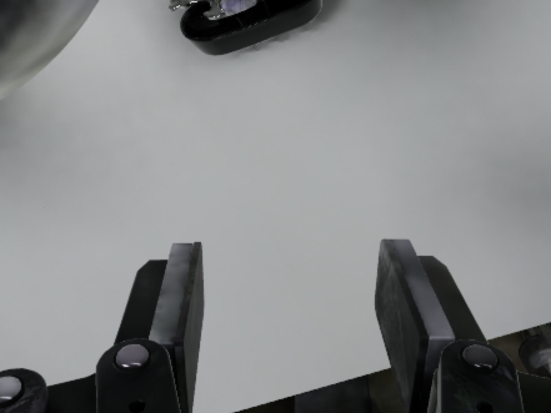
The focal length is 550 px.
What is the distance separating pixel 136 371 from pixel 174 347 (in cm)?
1.2

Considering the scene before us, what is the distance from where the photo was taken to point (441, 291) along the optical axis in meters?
0.117

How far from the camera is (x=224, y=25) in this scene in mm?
289

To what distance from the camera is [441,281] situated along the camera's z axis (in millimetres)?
121

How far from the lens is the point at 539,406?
3.55 inches

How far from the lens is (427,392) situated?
0.106 meters

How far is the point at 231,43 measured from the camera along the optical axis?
0.905 feet

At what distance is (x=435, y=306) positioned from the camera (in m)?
0.108

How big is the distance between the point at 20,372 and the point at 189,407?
0.108 ft

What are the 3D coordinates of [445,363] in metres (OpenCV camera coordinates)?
(0.028, 0.026, 0.091)

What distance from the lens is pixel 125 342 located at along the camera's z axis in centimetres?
9.3

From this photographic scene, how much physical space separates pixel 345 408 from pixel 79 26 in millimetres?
616

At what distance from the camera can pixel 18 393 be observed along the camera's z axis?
0.271 feet

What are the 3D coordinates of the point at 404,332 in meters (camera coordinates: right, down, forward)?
(0.026, 0.025, 0.112)

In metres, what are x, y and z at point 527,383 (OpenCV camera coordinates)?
(0.042, 0.030, 0.095)

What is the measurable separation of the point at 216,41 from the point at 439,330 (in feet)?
0.685
